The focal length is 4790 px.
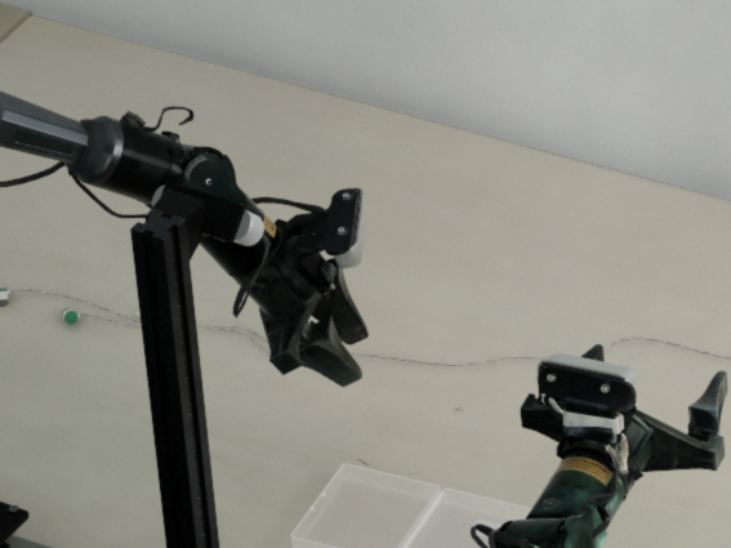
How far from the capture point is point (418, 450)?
4126 mm

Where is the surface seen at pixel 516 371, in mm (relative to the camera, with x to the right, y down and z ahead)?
(133, 86, 4208)

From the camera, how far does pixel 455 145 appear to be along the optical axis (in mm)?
4500

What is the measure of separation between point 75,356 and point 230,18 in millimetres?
475

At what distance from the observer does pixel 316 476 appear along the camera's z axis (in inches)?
161.65

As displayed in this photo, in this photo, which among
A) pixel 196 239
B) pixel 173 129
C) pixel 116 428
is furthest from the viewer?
pixel 173 129

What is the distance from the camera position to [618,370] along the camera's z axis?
365.2 cm

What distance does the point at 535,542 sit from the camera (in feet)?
11.821

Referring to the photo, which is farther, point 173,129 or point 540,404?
point 173,129

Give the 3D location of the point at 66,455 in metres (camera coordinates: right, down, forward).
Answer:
(-0.259, 0.157, 4.152)

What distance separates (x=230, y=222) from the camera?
3.611m

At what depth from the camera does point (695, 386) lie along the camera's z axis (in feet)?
13.696

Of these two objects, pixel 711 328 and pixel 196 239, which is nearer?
pixel 196 239

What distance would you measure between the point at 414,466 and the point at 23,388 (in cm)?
37.1

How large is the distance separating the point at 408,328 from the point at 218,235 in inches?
26.70

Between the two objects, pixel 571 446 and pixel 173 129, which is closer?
pixel 571 446

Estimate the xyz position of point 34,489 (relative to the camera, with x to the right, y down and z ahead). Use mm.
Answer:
(-284, 185, 4117)

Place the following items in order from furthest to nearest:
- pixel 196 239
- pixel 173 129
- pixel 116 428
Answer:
pixel 173 129
pixel 116 428
pixel 196 239

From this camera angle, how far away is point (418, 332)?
4265 millimetres

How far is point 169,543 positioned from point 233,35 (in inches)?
37.56

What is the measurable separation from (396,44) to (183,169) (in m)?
0.644

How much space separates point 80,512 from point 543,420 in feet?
1.695

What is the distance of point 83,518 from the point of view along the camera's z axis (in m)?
4.079
